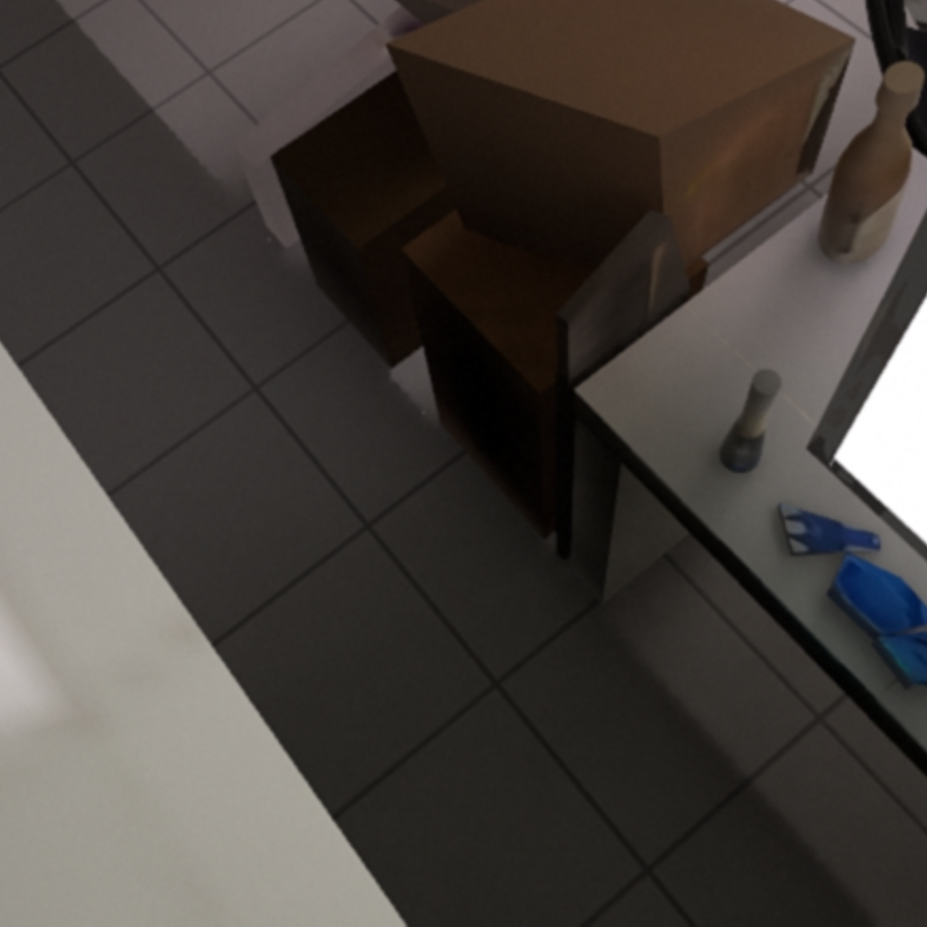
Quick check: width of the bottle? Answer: Something like 0.08 m.
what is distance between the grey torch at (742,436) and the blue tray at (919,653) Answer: ~0.30 m
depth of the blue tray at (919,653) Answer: I'd say 1.22 m.
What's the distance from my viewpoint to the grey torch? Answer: I'd say 1.29 m.
